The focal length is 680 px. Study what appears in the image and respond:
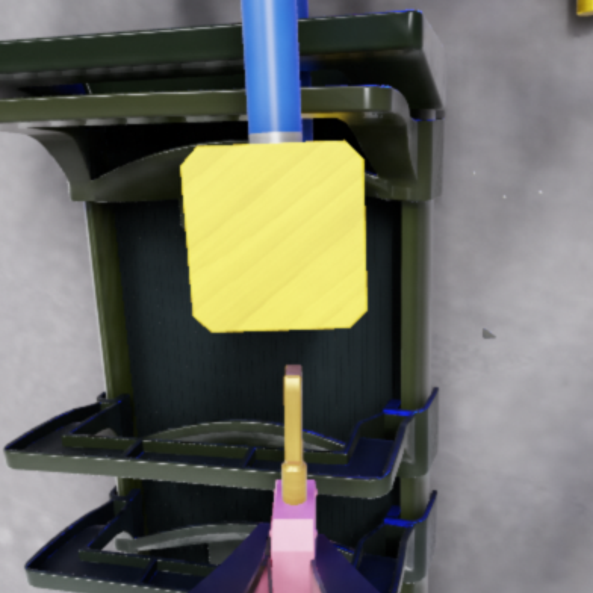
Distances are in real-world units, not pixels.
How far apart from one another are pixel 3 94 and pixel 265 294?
0.376 feet

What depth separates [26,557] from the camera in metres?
0.285

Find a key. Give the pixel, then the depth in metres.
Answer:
[294, 506], 0.127 metres

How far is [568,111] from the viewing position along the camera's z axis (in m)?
0.195

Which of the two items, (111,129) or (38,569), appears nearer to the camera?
(38,569)

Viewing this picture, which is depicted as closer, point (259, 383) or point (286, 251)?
point (286, 251)

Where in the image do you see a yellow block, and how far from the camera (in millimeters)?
[289,221], 94 millimeters

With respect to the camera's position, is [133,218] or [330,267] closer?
[330,267]

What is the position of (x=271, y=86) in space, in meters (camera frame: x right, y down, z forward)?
(-0.004, -0.030, 0.098)

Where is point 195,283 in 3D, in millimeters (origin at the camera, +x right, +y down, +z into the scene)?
(-14, -2, 97)

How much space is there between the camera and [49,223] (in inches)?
9.67

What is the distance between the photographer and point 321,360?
0.735 feet

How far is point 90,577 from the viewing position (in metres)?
0.182

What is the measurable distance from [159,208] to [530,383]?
0.437ft

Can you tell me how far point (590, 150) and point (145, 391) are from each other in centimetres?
16.5

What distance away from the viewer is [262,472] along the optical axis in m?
0.159

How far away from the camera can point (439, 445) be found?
0.747ft

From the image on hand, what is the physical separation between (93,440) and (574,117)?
16.3cm

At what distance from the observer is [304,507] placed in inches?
4.99
